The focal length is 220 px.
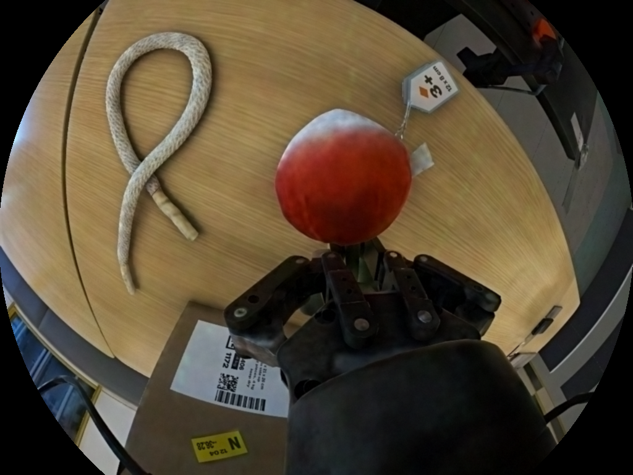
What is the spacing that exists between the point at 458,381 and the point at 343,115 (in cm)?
12.2

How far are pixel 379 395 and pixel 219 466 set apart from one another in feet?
0.670

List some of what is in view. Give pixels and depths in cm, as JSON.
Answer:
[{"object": "white rope", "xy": [185, 125], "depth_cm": 14.2}]

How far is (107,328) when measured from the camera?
32.3cm

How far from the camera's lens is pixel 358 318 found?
73mm

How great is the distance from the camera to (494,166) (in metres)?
0.173

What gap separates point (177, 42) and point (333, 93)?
145mm

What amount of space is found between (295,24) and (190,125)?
12.2cm

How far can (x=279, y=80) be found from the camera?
5.61 inches

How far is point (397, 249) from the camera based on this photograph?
0.220 m

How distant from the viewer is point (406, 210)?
0.654 ft

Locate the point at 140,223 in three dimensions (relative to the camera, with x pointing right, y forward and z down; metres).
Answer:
(-0.207, 0.200, -0.016)

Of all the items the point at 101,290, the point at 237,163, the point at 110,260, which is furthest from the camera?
the point at 101,290

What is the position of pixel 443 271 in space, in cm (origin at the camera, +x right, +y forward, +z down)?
(6.9, 10.5, 1.9)

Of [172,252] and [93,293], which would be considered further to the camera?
[93,293]

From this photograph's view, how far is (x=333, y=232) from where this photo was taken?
0.380 feet

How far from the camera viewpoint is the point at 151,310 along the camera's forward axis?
27.2cm

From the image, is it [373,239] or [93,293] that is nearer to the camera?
[373,239]
